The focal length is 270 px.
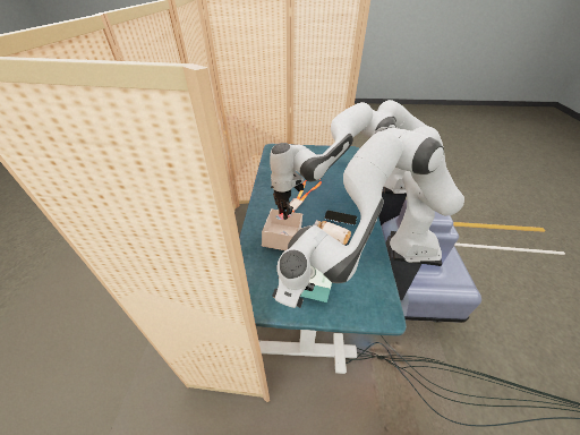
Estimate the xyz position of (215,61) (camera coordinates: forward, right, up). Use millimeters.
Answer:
(1774, -488, 1025)

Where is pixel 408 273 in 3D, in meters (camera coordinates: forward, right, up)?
(1.287, 0.565, -0.268)

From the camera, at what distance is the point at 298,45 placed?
1.794 m

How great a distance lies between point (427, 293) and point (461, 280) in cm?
25.4

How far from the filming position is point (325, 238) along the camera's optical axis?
0.708m

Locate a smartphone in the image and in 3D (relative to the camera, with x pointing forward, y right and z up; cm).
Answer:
(332, 216), at (141.4, 22.3, 0.3)

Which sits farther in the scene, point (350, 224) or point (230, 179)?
point (230, 179)

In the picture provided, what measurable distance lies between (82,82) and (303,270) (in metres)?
0.530

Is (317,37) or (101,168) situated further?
(317,37)

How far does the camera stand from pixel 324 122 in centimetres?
215.5

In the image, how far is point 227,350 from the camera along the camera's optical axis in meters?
1.053

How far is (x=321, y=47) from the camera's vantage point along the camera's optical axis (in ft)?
5.906

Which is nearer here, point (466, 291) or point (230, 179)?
point (466, 291)

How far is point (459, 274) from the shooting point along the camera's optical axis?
158.6cm

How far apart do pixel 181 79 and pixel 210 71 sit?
164.3cm

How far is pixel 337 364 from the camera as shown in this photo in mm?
1545

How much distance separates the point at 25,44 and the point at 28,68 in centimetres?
29.2

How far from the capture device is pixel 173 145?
0.456m
